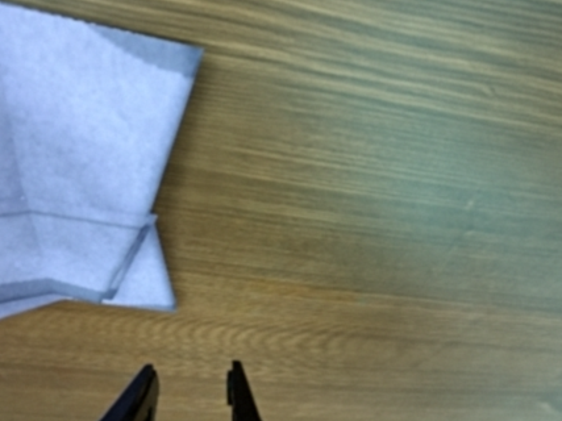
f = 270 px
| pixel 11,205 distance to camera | 10.4 cm |
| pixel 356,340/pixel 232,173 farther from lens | pixel 356,340 |
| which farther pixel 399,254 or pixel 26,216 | pixel 399,254 |
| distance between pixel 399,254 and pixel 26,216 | 21.1 cm |
